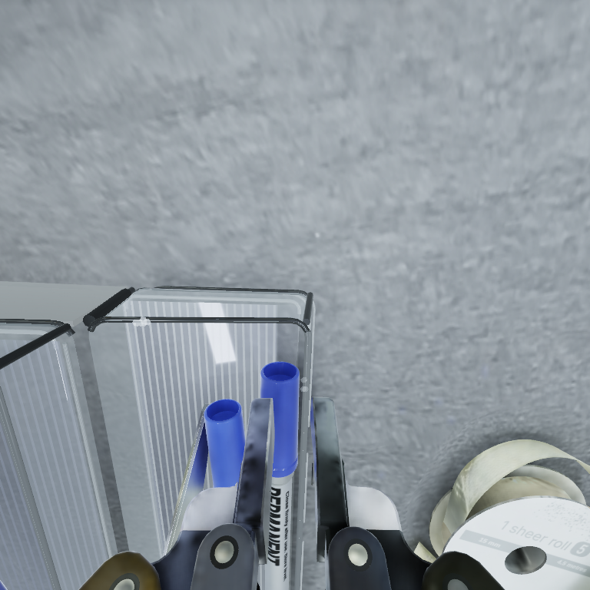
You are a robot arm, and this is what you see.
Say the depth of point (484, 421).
Around 167 mm

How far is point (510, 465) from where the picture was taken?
Around 157 mm

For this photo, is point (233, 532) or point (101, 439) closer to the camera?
Point (233, 532)

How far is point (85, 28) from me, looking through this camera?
Around 118 mm

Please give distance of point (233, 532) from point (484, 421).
Around 140 mm

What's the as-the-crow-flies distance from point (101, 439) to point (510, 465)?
Around 194 mm

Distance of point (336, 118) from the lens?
Around 125 mm

